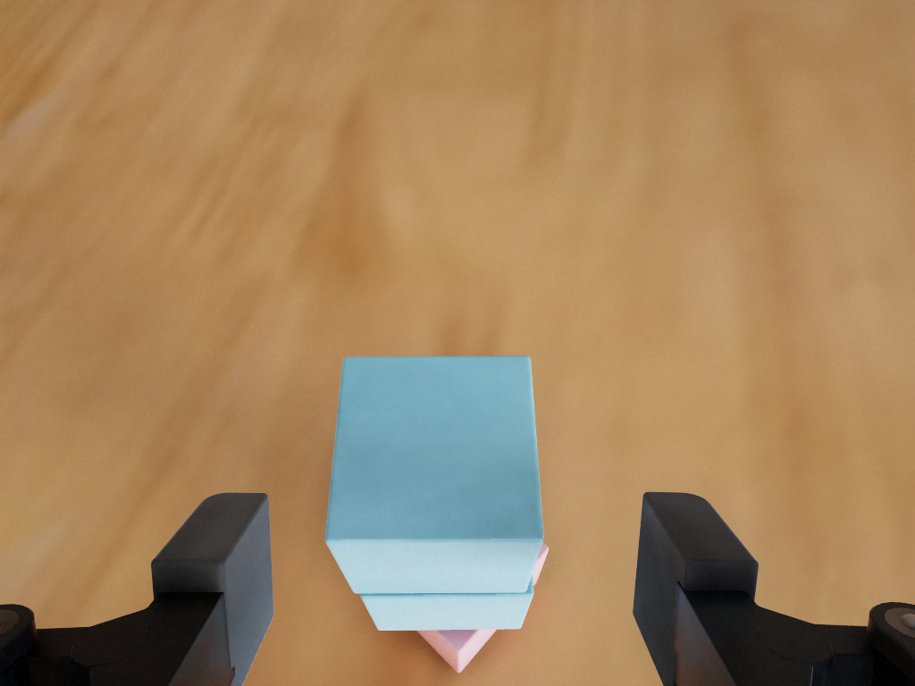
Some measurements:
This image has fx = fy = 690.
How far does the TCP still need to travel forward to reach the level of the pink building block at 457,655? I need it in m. 0.048m
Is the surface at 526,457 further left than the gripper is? no
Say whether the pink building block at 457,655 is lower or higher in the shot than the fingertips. lower
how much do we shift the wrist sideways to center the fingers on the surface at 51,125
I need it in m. left by 0.162m
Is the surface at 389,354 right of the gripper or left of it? left
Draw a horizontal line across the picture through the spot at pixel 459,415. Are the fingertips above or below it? below
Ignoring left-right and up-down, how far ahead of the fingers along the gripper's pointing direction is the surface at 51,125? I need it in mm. 208mm
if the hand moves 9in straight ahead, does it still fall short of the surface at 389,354 no
